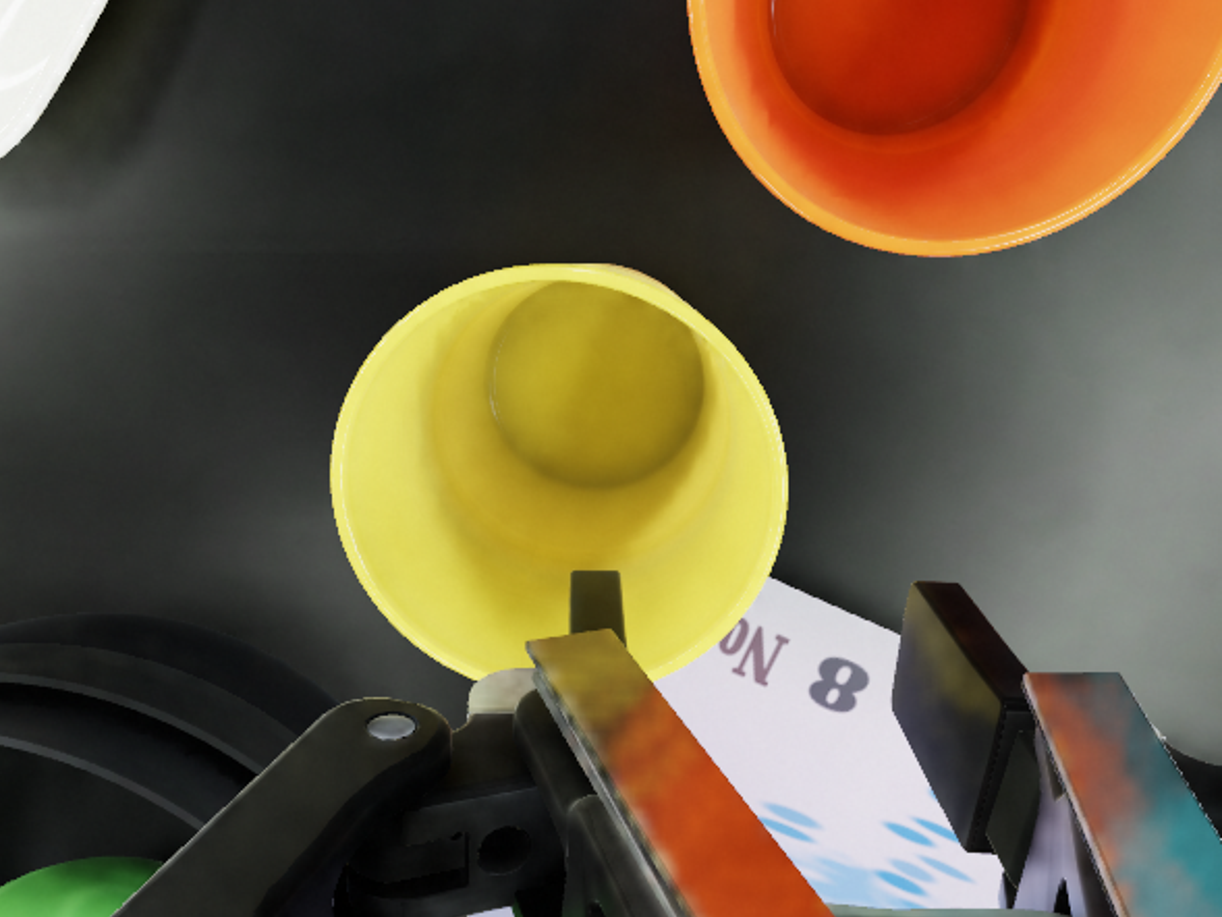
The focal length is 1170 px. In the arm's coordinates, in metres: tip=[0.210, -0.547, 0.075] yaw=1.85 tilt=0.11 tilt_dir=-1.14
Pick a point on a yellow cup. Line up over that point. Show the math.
Yellow cup: pixel (602, 451)
Going straight down, the gripper lands at: (748, 536)
Offset right in the image ≈ -0.032 m
Offset up in the image ≈ -0.006 m (measured parallel to the ground, though from here the point appears above the landing spot)
Image right, in the arm's axes = (cos(yaw), sin(yaw)) = (cos(1.85), sin(1.85)) = (-0.276, 0.961)
Image up, in the arm's axes = (-sin(yaw), cos(yaw)) = (-0.961, -0.276)
Move = offset right × image right + offset up × image up = -0.032 × (-0.276, 0.961) + (-0.006) × (-0.961, -0.276) = (0.015, -0.029) m
Goal = tip + move = (0.210, -0.547) + (0.015, -0.029) = (0.225, -0.576) m
Length of the move = √(0.015² + (-0.029)²) = 0.033 m
Lined up before the move (within 0.02 m)? 0.033 ≥ 0.02, so no
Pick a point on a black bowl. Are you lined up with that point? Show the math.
Black bowl: pixel (283, 685)
Going straight down, the gripper lands at: (748, 536)
Offset right in the image ≈ -0.100 m
Offset up in the image ≈ -0.056 m
Image right, in the arm's axes = (cos(yaw), sin(yaw)) = (cos(1.85), sin(1.85)) = (-0.276, 0.961)
Image up, in the arm's axes = (-sin(yaw), cos(yaw)) = (-0.961, -0.276)
Move = offset right × image right + offset up × image up = -0.100 × (-0.276, 0.961) + (-0.056) × (-0.961, -0.276) = (0.081, -0.081) m
Goal = tip + move = (0.210, -0.547) + (0.081, -0.081) = (0.291, -0.628) m
Length of the move = √(0.081² + (-0.081)²) = 0.115 m
Lined up (within 0.02 m)? 0.115 ≥ 0.02, so no
